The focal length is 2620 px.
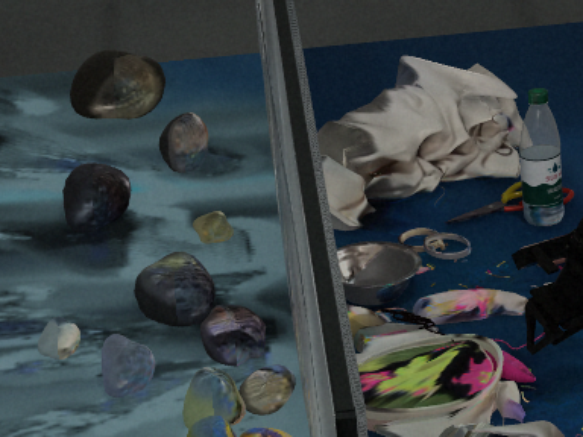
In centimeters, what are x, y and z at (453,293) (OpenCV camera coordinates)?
(25.0, 11.6, 405.1)

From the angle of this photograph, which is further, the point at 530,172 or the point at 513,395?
the point at 530,172

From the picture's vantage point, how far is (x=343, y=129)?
450.3 centimetres

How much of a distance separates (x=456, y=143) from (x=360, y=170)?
17.4 cm

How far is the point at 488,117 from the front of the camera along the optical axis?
448.0 centimetres

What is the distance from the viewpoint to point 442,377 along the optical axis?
3.76m

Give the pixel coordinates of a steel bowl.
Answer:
[371,278]

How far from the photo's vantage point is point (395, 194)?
446.7 cm

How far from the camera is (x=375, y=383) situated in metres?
3.79

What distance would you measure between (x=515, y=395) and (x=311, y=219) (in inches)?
35.27

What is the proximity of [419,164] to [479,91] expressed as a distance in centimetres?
16.4

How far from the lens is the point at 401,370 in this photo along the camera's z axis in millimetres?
3812

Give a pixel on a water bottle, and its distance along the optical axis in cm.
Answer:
[541,211], 431.8 cm

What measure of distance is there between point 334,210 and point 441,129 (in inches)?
9.29

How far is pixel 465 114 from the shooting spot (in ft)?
14.78

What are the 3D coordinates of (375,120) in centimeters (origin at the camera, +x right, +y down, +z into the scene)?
(14.4, -16.8, 449.3)

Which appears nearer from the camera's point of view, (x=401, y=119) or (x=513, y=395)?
(x=513, y=395)

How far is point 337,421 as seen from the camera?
251.0 centimetres

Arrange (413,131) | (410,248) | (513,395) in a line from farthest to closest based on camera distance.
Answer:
1. (413,131)
2. (410,248)
3. (513,395)

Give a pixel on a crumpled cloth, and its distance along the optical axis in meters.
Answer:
[428,99], 4.483 meters
